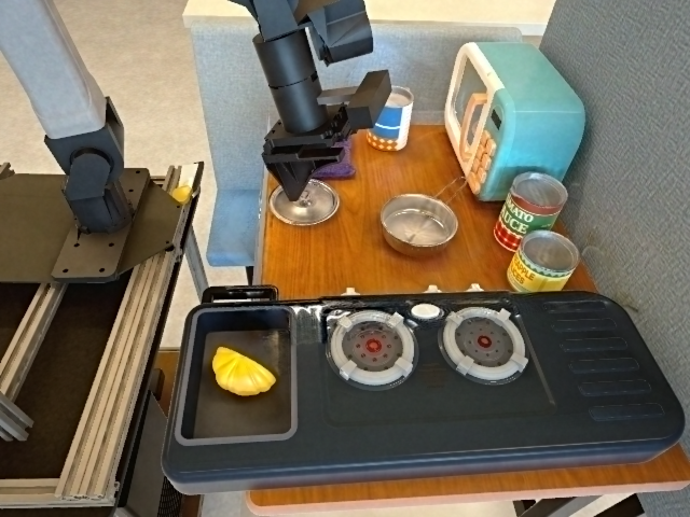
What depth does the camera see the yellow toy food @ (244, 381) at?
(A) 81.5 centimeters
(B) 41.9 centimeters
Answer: (B)
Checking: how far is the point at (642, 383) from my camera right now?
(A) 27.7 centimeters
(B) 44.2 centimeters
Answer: (B)
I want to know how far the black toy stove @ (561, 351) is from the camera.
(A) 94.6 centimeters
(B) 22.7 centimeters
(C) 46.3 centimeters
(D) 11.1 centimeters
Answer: (C)
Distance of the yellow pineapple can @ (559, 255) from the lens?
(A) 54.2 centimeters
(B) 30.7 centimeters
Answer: (A)
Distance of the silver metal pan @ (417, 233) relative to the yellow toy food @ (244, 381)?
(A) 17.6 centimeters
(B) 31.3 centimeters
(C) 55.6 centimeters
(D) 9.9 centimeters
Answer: (B)
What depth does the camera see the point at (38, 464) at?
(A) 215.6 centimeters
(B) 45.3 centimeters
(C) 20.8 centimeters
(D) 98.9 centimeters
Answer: (B)
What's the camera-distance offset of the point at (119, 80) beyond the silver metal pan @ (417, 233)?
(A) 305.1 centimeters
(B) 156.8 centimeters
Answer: (B)
